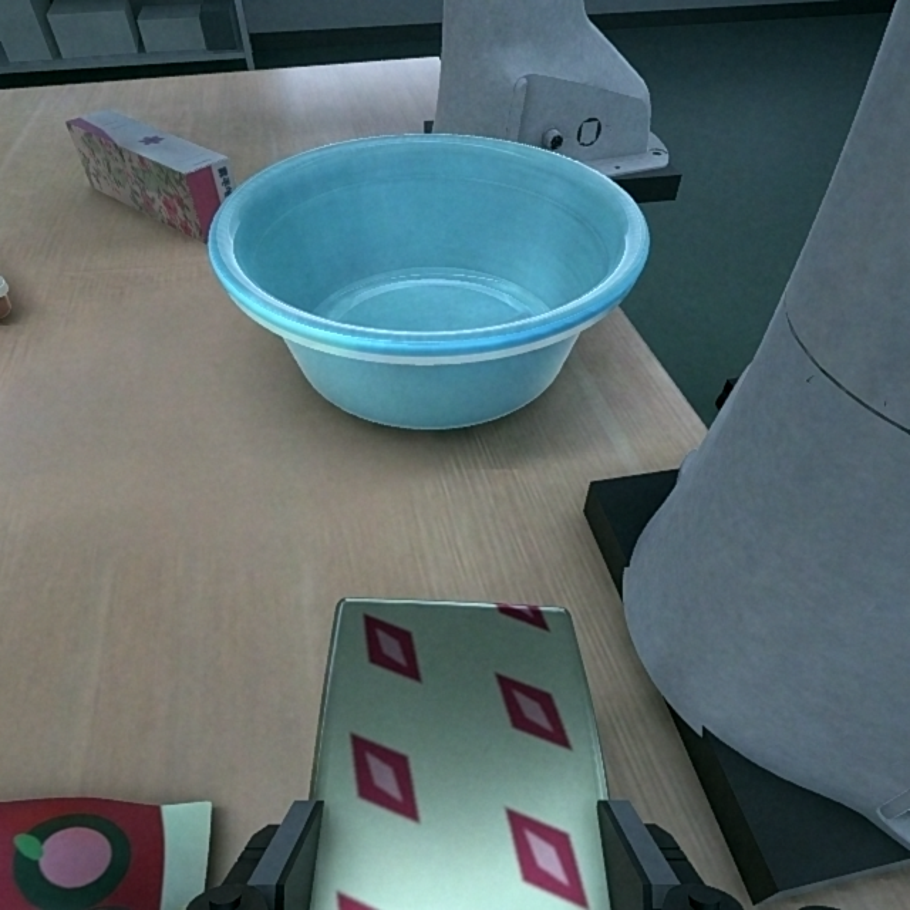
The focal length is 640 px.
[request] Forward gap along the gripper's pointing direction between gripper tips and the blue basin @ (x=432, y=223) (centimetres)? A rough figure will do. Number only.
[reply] 29
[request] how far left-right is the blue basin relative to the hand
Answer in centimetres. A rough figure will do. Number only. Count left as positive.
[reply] +2
